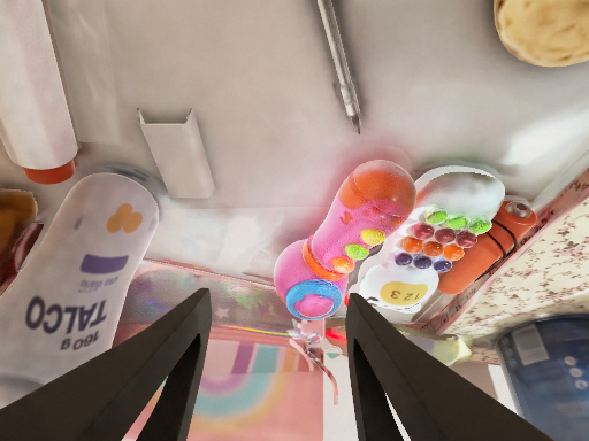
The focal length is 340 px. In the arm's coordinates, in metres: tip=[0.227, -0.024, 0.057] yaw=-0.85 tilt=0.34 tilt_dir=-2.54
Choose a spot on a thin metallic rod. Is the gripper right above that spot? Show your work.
Thin metallic rod: pixel (354, 111)
Spot straight below the gripper: (298, 102)
Error right in the picture ≈ 0.033 m
Error up in the picture ≈ 0.003 m
Picture right, in the arm's axes = (cos(yaw), sin(yaw)) = (cos(-0.85), sin(-0.85)) = (0.660, -0.751)
Picture up, in the arm's axes = (-sin(yaw), cos(yaw)) = (0.751, 0.660)
Move = error right × picture right + error up × picture up = 0.033 × (0.660, -0.751) + 0.003 × (0.751, 0.660) = (0.024, -0.023) m
New position = tip + move = (0.227, -0.024) + (0.024, -0.023) = (0.251, -0.047) m
Distance to move = √(0.024² + (-0.023)²) = 0.033 m
Lined up (within 0.02 m)? 0.033 ≥ 0.02, so no
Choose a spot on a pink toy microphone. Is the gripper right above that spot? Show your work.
Pink toy microphone: pixel (353, 214)
Spot straight below the gripper: (298, 102)
Error right in the picture ≈ 0.040 m
Error up in the picture ≈ -0.050 m
Picture right, in the arm's axes = (cos(yaw), sin(yaw)) = (cos(-0.85), sin(-0.85)) = (0.660, -0.751)
Picture up, in the arm's axes = (-sin(yaw), cos(yaw)) = (0.751, 0.660)
Move = error right × picture right + error up × picture up = 0.040 × (0.660, -0.751) + (-0.050) × (0.751, 0.660) = (-0.011, -0.063) m
New position = tip + move = (0.227, -0.024) + (-0.011, -0.063) = (0.216, -0.087) m
Distance to move = √((-0.011)² + (-0.063)²) = 0.064 m
Lined up (within 0.02 m)? 0.064 ≥ 0.02, so no
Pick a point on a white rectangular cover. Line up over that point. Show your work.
White rectangular cover: pixel (185, 180)
Spot straight below the gripper: (298, 102)
Error right in the picture ≈ -0.078 m
Error up in the picture ≈ -0.060 m
Picture right, in the arm's axes = (cos(yaw), sin(yaw)) = (cos(-0.85), sin(-0.85)) = (0.660, -0.751)
Picture up, in the arm's axes = (-sin(yaw), cos(yaw)) = (0.751, 0.660)
Move = error right × picture right + error up × picture up = -0.078 × (0.660, -0.751) + (-0.060) × (0.751, 0.660) = (-0.097, 0.019) m
New position = tip + move = (0.227, -0.024) + (-0.097, 0.019) = (0.130, -0.005) m
Distance to move = √((-0.097)² + 0.019²) = 0.099 m
Already lined up (within 0.02 m)? 0.099 ≥ 0.02, so no
